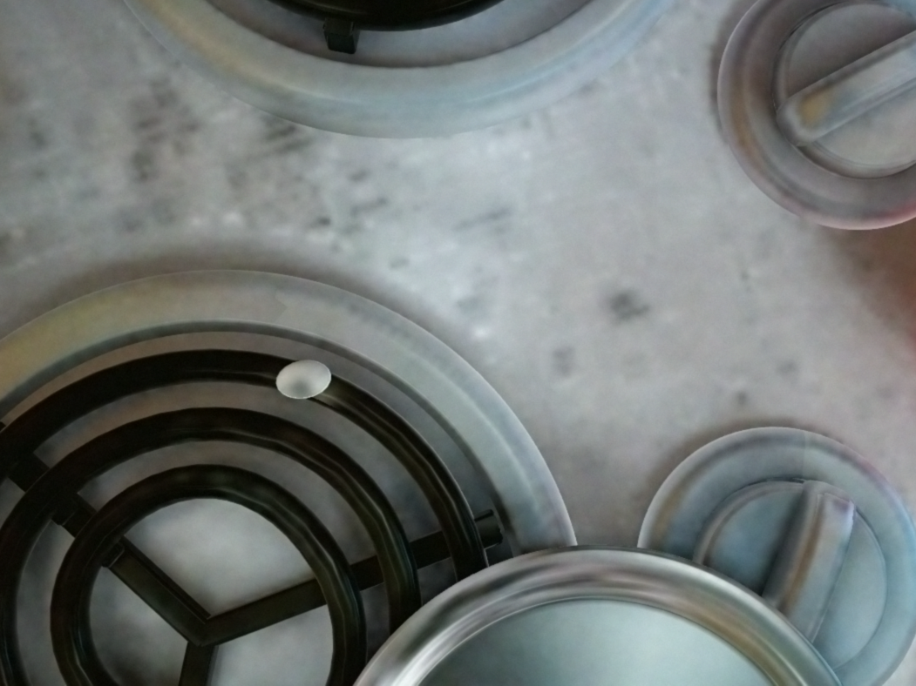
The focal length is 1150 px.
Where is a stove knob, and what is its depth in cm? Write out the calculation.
Pixel: (841, 71)
Edge pixels: (836, 172), (892, 4)
Size in pixels = sqrt((892 - 836)**2 + (172 - 4)**2) = 177 px
True size ~ 3.5 cm
Depth = focal length * true size / size in pixels = 1150 * 3.5 / 177 = 22.7 cm
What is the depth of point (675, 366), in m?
0.225
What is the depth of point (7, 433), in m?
0.201
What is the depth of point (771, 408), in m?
0.224
